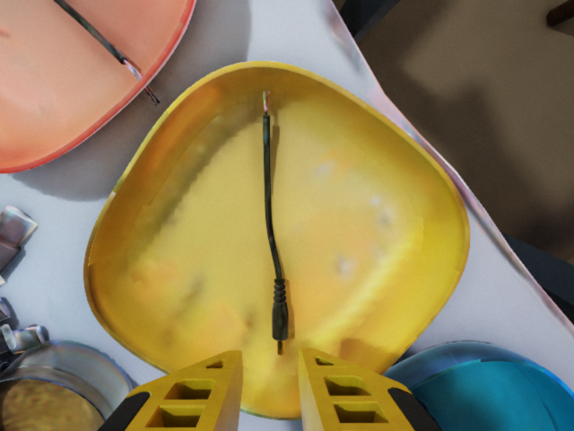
If I'm looking through this camera, how far away is the barrel plug cable at (278, 310)? (Unit: centimetres) About 16.7 cm.
If I'm looking through this camera, how far away is point (253, 103)? (Unit: centimetres) About 14.3 cm.
If I'm looking through this camera, how far away is point (97, 314)? (Unit: centimetres) About 14.1 cm.
If I'm looking through this camera, how far away is point (240, 272)? (Unit: centimetres) About 17.0 cm.
